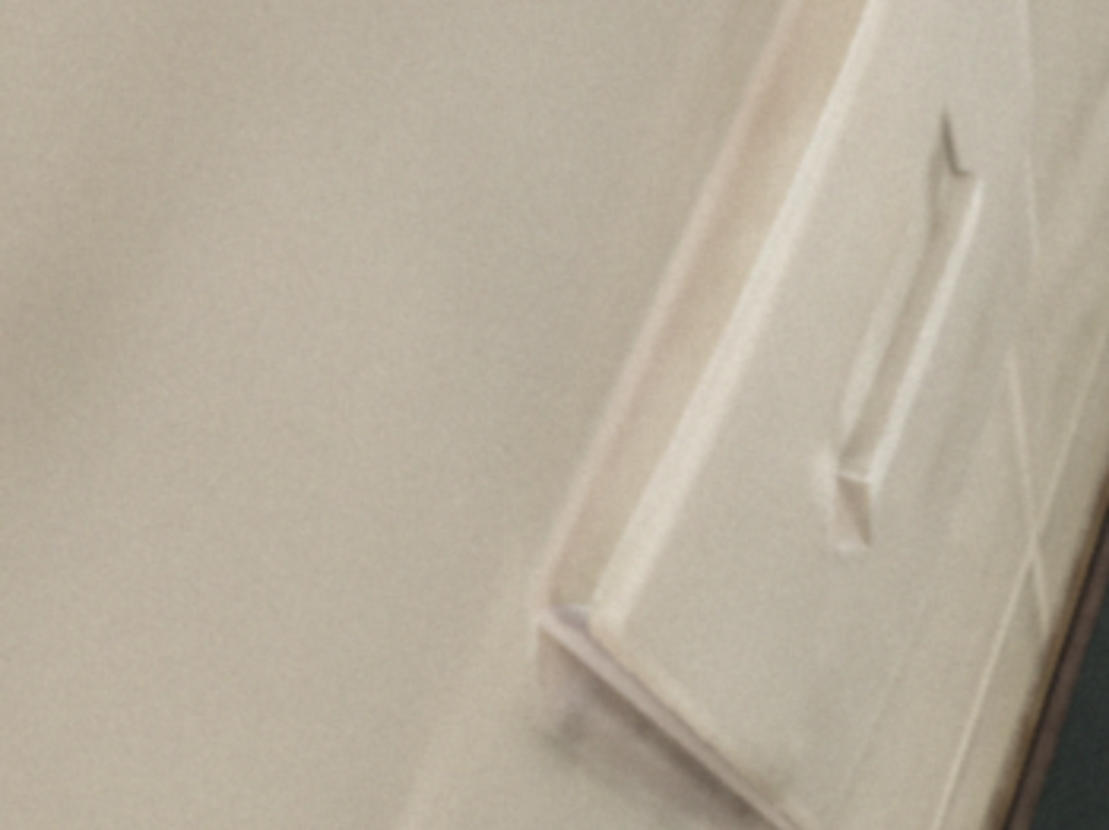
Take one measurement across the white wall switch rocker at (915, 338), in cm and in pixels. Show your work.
Actual size ≈ 4.6 cm
Opposite edges: (850, 513), (977, 174)
Size in pixels = sqrt((977 - 850)^2 + (513 - 174)^2) = 362 px
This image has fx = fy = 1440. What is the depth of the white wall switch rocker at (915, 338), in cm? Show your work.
Distance = focal length * actual size / size in pixels = 1440 * 4.6 / 362 = 18.3 cm
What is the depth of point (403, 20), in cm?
9.0
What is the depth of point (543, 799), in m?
0.142
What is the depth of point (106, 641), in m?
0.081
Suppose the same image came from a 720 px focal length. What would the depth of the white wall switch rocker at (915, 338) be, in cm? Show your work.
Distance = focal length * actual size / size in pixels = 720 * 4.6 / 362 = 9.1 cm
